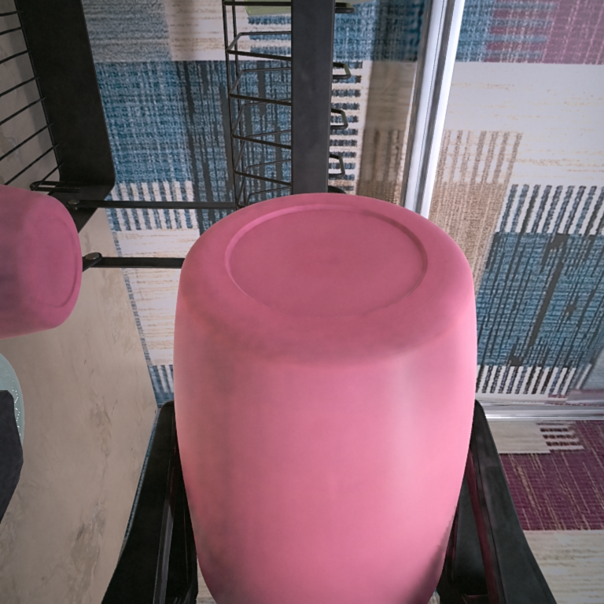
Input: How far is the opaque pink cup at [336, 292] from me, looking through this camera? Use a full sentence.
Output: The estimated depth of the opaque pink cup at [336, 292] from the camera is 9.5 centimeters.
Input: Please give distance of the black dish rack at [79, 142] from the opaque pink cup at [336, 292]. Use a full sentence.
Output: The black dish rack at [79, 142] and the opaque pink cup at [336, 292] sit about 42.8 centimeters from each other.
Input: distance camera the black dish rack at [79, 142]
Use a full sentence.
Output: The camera depth at the black dish rack at [79, 142] is 44.9 centimeters.
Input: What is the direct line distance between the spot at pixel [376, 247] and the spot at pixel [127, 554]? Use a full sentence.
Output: The actual distance between the spot at pixel [376, 247] and the spot at pixel [127, 554] is close to 9.2 centimeters.
